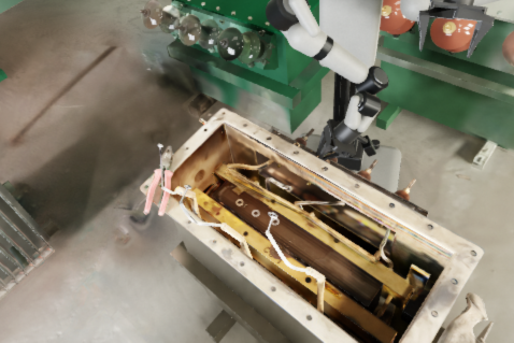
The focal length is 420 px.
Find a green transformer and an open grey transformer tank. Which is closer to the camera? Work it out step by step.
Green transformer: pixel (212, 20), depth ≈ 191.4 cm
Open grey transformer tank: pixel (341, 272), depth ≈ 105.2 cm
Depths: 105.2 < 191.4
Closer: open grey transformer tank
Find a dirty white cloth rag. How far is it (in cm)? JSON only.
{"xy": [473, 313], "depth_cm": 92.8}
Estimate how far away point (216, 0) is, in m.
2.00
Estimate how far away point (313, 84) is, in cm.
203.5
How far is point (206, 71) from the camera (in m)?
2.27
